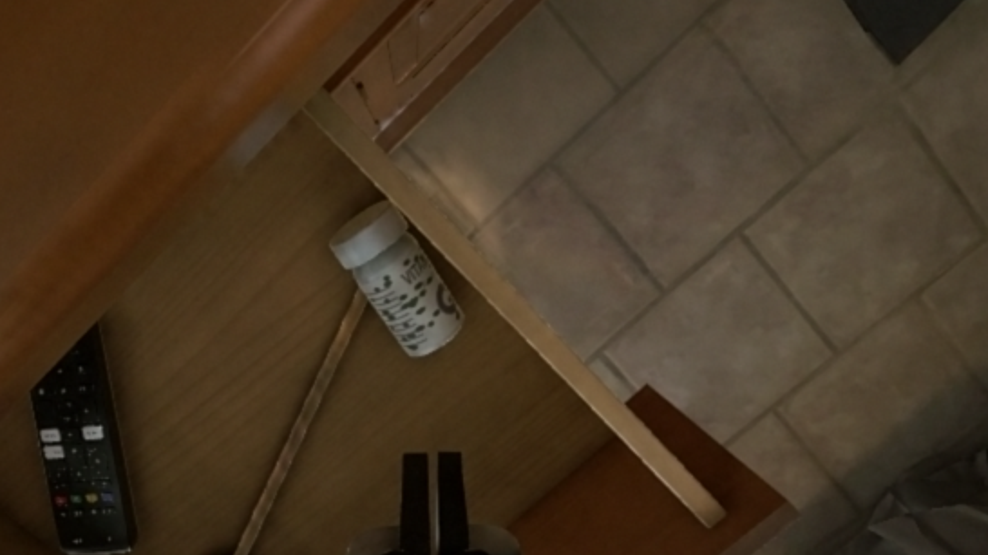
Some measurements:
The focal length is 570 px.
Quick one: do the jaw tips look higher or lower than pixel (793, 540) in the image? higher
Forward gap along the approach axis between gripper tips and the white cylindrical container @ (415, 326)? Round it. 0.14 m
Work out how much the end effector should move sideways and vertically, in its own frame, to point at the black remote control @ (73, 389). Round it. 0.20 m to the left / 0.06 m down
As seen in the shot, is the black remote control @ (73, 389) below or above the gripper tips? above
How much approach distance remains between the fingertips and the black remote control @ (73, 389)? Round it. 0.15 m
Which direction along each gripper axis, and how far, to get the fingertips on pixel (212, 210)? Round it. 0.12 m to the left / 0.04 m up / 0.19 m forward
